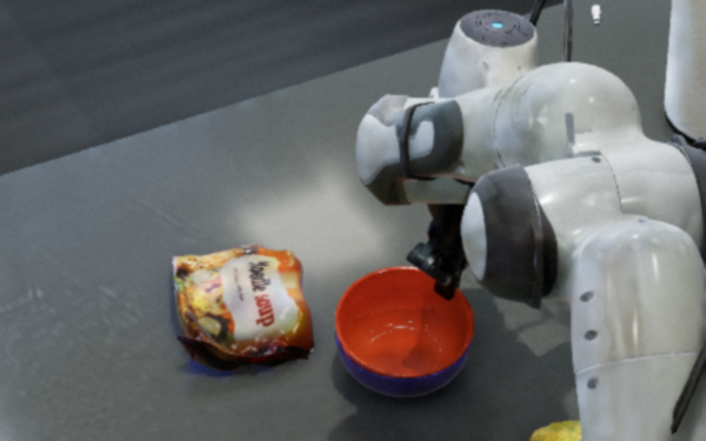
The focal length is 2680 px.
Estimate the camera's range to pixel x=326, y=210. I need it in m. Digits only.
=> 2.89
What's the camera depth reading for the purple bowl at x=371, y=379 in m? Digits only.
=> 2.62
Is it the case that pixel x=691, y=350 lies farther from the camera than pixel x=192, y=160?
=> No.
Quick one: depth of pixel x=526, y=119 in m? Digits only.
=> 2.09
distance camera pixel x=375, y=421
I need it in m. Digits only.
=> 2.63
